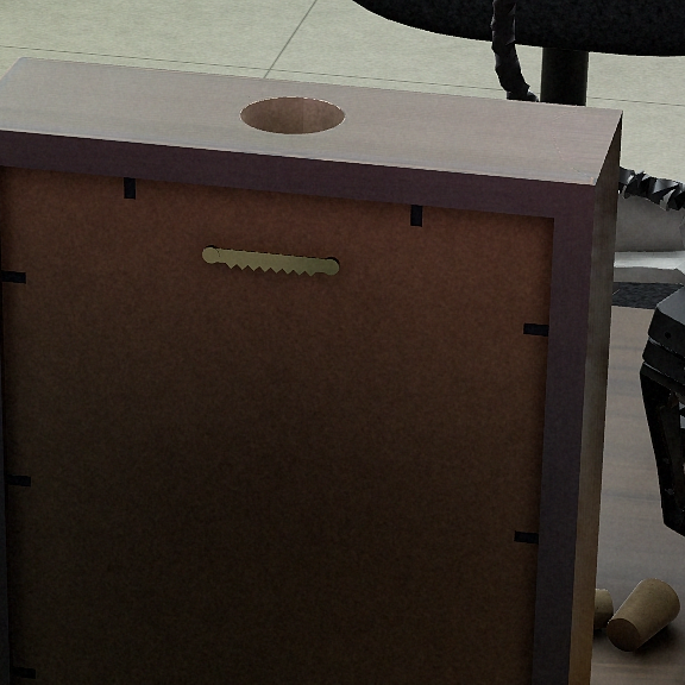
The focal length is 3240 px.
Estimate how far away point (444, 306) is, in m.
1.10
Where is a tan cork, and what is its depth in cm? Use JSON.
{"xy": [645, 613], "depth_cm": 133.2}
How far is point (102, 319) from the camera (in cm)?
113.4
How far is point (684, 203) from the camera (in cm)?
125.1
